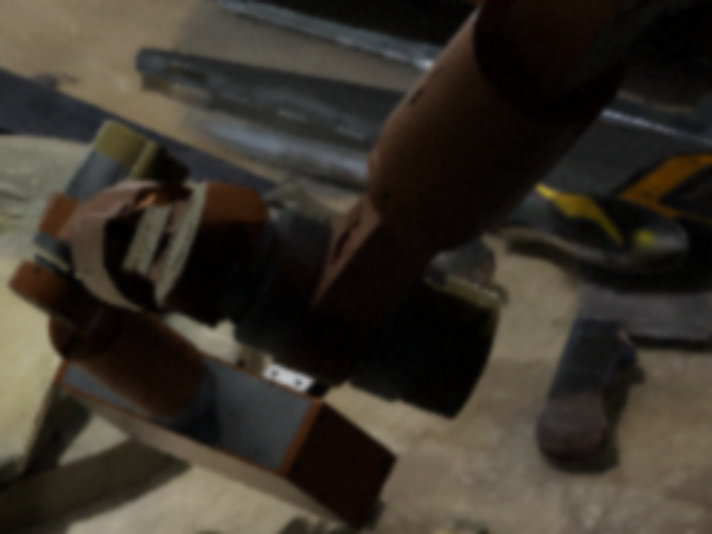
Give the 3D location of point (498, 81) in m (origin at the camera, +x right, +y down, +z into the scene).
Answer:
(0.057, -0.075, 2.740)

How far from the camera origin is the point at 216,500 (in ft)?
11.703

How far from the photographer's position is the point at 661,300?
375.8 cm

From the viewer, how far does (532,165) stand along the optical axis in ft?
9.115

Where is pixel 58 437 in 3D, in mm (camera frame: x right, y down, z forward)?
(-155, 89, 3557)

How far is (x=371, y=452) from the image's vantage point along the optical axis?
3.405m

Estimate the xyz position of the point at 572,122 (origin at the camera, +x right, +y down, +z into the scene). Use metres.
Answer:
(0.088, -0.059, 2.745)

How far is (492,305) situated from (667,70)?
3.522ft

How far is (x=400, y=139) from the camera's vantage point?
2817 mm

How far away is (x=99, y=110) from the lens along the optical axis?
12.955 ft

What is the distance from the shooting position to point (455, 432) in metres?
3.636

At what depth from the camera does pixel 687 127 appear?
394.0 cm

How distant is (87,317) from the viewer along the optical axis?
3280mm
